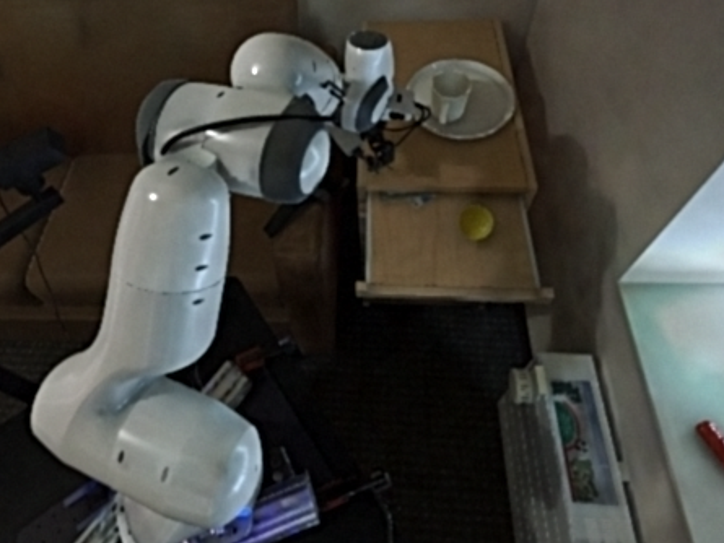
**Question:** For this image, is the camera closer to point column 345, row 212 or not, when compared with point column 300, row 280? Write 1 for yes and 0 for no.
**Answer:** 0

**Question:** Compute the depth of point column 706, row 309 in camera coordinates. In m, please.
**Answer:** ~1.06 m

**Question:** In terms of distance from the camera, does point column 602, row 412 exceed point column 34, row 93? Write 1 for yes and 0 for no.
**Answer:** 0

**Question:** How far is point column 28, row 111 from me, looking through this camera? In m, please.
**Answer:** ~1.51 m

**Question:** How far apart, point to point, are point column 34, row 93 and point column 28, row 111? In m, please.
**Answer:** ~0.07 m

**Question:** How far away does point column 394, row 321 sit from the point where this was shot? In m, please.
**Answer:** ~1.86 m

